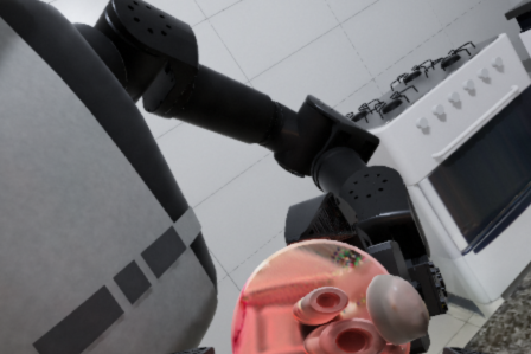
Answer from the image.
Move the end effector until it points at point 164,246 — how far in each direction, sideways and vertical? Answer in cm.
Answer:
left: 12.8, then up: 1.3
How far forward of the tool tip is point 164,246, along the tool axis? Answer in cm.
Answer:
14.8
